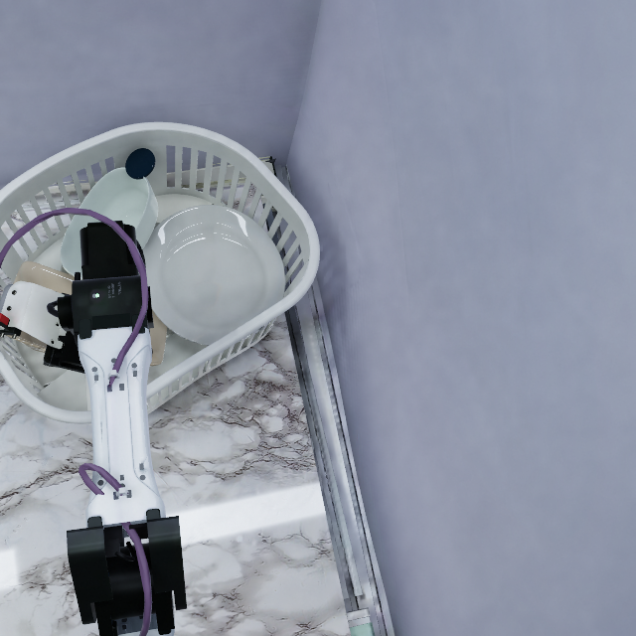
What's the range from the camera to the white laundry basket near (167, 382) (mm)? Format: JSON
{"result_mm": 980}
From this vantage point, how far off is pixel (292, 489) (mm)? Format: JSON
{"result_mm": 1118}
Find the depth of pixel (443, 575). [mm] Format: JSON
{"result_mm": 890}
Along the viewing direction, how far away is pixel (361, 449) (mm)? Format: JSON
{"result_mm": 1146}
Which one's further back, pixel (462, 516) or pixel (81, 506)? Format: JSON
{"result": "pixel (81, 506)"}
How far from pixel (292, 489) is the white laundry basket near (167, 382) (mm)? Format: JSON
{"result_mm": 248}
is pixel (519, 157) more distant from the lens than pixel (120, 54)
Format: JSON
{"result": false}
